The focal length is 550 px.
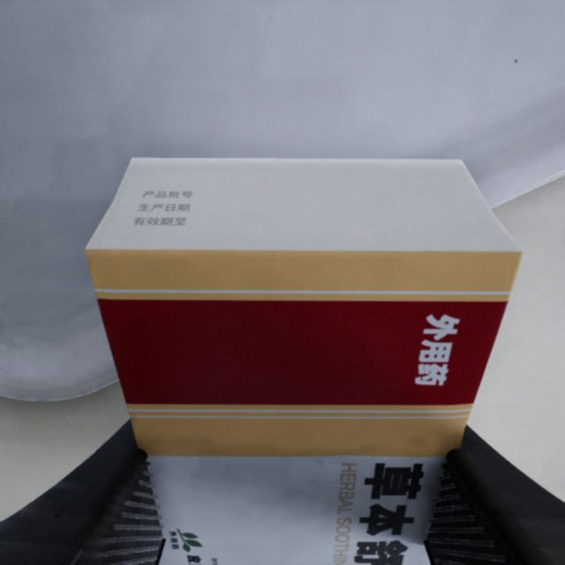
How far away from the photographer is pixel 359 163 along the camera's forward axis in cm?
9.5

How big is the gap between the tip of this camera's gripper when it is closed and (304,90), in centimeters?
8.2

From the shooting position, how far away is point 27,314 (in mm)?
154

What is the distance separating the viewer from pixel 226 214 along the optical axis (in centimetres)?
8.2

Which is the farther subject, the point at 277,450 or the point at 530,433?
the point at 530,433

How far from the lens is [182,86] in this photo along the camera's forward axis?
0.13 m

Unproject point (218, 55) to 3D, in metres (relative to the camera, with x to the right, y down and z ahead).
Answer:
(-0.015, -0.052, 0.126)

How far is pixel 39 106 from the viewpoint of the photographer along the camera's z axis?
12.8 cm

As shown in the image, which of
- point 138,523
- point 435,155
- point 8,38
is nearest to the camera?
point 138,523

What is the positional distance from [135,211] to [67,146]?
0.06 meters

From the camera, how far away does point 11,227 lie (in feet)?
0.46

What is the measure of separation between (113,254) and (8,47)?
76 millimetres

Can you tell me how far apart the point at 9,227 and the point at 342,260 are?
0.338 ft

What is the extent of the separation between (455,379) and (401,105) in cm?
7.7

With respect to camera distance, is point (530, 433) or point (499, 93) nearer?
point (499, 93)

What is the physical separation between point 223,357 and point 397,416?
3.1 centimetres

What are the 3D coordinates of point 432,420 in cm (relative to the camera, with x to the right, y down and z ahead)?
(2.5, 2.3, 9.3)

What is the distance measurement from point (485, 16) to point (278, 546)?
127 mm

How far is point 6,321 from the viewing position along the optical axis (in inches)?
6.07

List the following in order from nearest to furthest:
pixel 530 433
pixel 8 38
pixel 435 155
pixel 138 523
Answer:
pixel 138 523, pixel 8 38, pixel 435 155, pixel 530 433

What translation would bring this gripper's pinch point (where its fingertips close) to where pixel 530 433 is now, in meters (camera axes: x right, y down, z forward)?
(0.088, 0.020, 0.081)

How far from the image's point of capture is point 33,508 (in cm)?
8.0

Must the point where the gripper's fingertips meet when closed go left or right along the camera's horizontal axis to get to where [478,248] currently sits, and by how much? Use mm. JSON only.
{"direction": "right", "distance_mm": 24}

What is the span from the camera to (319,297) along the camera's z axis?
0.260 feet

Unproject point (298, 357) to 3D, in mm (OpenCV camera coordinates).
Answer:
(3, 12, 85)

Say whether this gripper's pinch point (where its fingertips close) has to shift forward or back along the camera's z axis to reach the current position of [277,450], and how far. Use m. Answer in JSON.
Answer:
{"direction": "back", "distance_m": 0.024}

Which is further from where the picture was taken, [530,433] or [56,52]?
[530,433]
